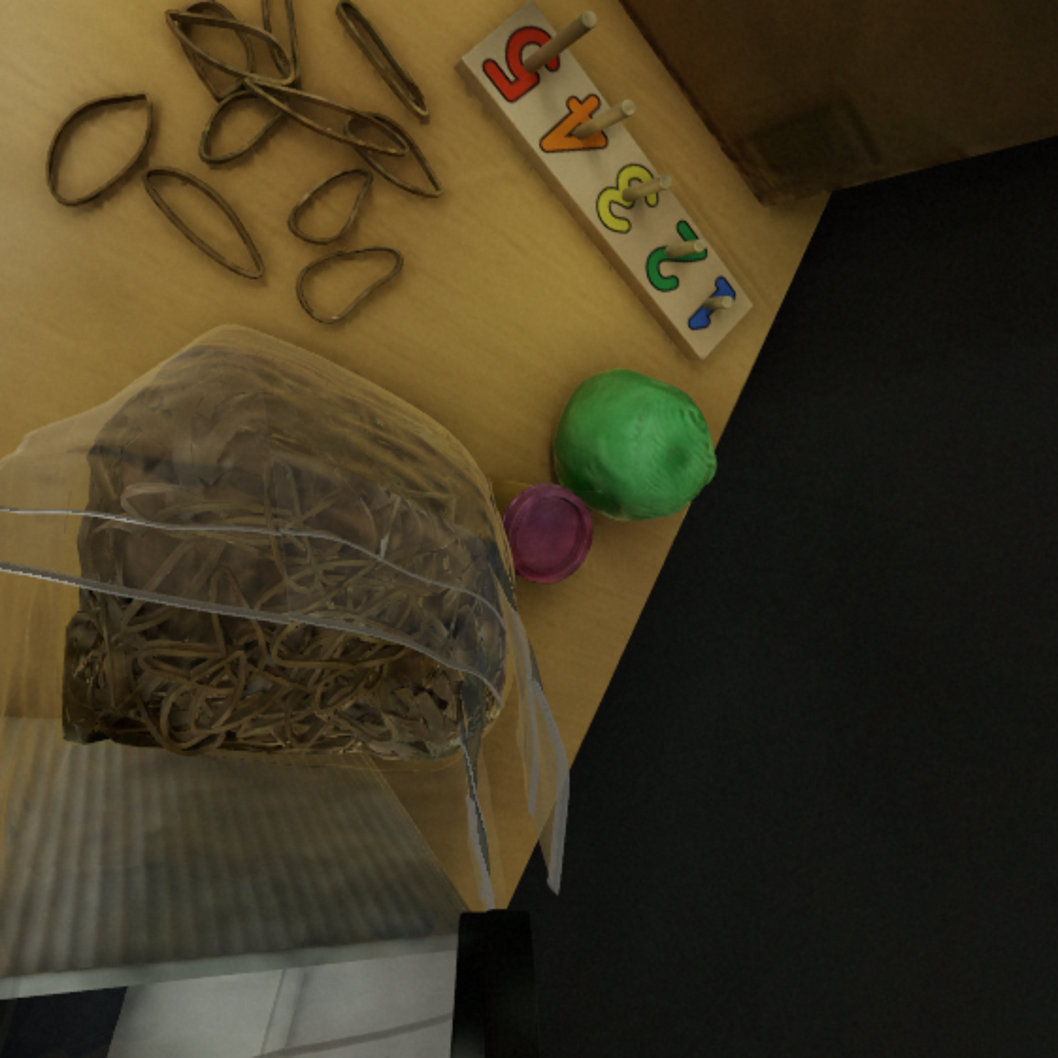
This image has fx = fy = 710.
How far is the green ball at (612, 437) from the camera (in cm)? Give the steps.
True size ≈ 8.2 cm
Endpoints: (562, 412), (707, 484)
Size in pixels = √((707 - 562)² + (484 - 412)²) = 162 px
Depth = focal length × true size / size in pixels = 710 × 8.2 / 162 = 35.9 cm
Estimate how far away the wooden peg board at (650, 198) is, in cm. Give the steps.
True size ≈ 20.9 cm
Endpoints: (506, 18), (744, 316)
Size in pixels = √((744 - 506)² + (316 - 18)²) = 381 px
Depth = focal length × true size / size in pixels = 710 × 20.9 / 381 = 38.9 cm
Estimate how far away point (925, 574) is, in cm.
34.7
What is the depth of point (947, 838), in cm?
29.5
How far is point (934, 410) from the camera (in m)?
0.38
